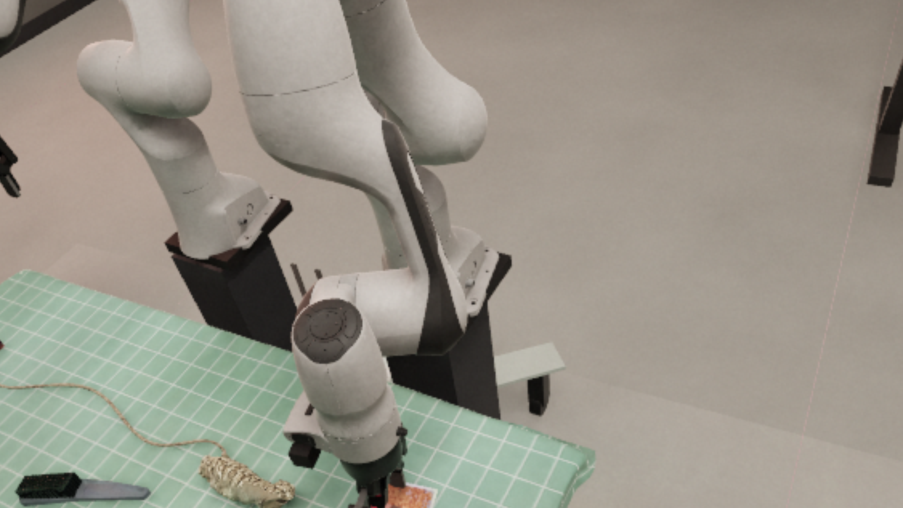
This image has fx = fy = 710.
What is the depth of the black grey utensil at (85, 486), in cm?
103.2
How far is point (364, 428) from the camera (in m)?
0.735
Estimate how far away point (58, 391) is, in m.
1.200
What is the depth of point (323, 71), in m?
0.609
